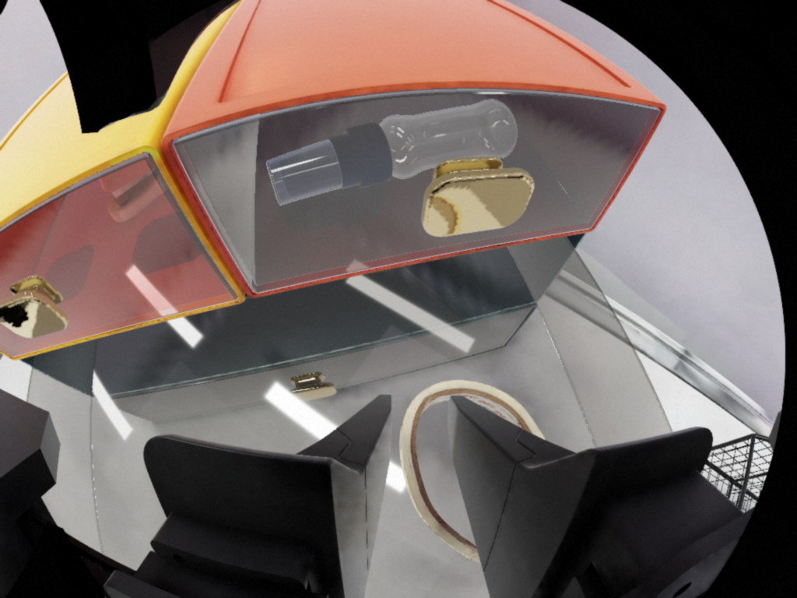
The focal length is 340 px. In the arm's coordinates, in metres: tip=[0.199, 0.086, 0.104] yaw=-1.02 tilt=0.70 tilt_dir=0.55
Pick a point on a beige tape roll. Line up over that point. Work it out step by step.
Beige tape roll: at (491, 397)
Spot straight below the gripper: (409, 431)
Offset right in the picture ≈ 0.042 m
Offset up in the picture ≈ 0.018 m
Picture right, in the arm's axes = (cos(yaw), sin(yaw)) = (cos(-1.02), sin(-1.02)) = (0.523, -0.852)
Picture up, in the arm's axes = (-sin(yaw), cos(yaw)) = (0.852, 0.523)
Move = offset right * picture right + offset up * picture up = 0.042 * (0.523, -0.852) + 0.018 * (0.852, 0.523) = (0.037, -0.026) m
Goal = tip + move = (0.199, 0.086) + (0.037, -0.026) = (0.236, 0.060) m
Length of the move = sqrt(0.037^2 + (-0.026)^2) = 0.045 m
Lined up before the move (within 0.02 m)? 0.045 >= 0.02, so no
